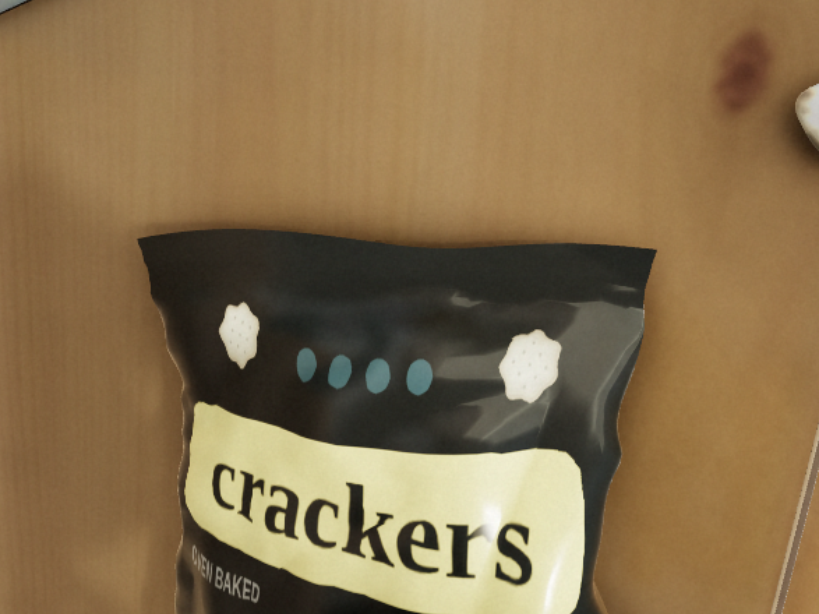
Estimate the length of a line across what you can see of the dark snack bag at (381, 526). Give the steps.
True size ≈ 8.9 cm
Edges: (181, 526), (602, 526)
Size in the image = 602 − 181 = 421 px
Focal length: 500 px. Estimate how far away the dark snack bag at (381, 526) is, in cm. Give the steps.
Distance from the camera = focal length × true size / size in the image = 500 × 8.9 / 421 = 10.6 cm
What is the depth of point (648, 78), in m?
0.099
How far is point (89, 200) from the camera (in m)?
0.159
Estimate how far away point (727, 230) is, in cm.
9.8
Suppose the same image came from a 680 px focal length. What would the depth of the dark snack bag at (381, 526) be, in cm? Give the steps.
Distance from the camera = focal length × true size / size in the image = 680 × 8.9 / 421 = 14.4 cm
